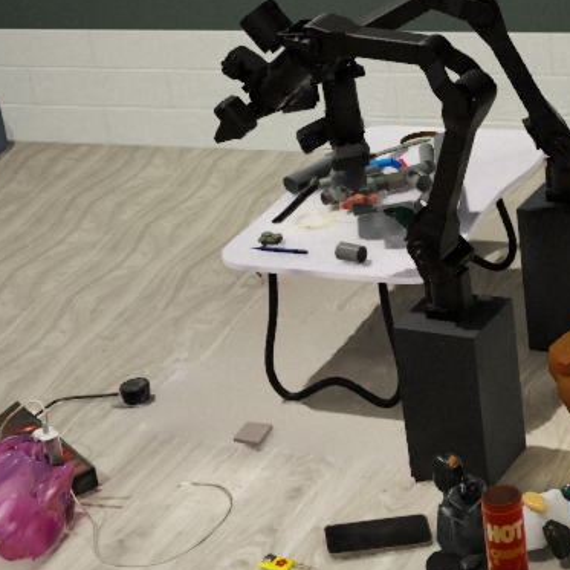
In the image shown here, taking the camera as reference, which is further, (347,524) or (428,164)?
(428,164)

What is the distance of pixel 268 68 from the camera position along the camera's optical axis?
2.948m

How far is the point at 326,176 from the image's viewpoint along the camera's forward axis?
138.81 inches

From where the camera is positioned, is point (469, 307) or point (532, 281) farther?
point (532, 281)

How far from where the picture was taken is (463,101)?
2.757 m

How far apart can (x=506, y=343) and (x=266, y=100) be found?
20.96 inches

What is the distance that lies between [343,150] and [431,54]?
17.97 inches

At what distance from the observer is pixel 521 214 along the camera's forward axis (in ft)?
10.869

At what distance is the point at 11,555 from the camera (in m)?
3.015

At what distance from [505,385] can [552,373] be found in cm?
21.8

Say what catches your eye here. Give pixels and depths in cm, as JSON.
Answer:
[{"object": "red snack can", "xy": [505, 544], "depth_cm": 268.2}, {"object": "white toy duck", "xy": [546, 520], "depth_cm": 283.9}, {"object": "black phone", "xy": [341, 544], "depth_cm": 292.0}]

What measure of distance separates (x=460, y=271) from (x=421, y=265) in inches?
2.61

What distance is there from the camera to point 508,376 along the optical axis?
3022 mm

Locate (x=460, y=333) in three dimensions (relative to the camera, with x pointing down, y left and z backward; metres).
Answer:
(0.074, -0.267, -2.917)

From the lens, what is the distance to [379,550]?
2.901 metres

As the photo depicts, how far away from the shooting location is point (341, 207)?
3392mm

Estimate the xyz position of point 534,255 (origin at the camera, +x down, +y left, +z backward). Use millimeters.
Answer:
(-51, -434, -3337)

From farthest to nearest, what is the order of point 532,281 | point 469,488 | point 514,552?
point 532,281 > point 469,488 > point 514,552
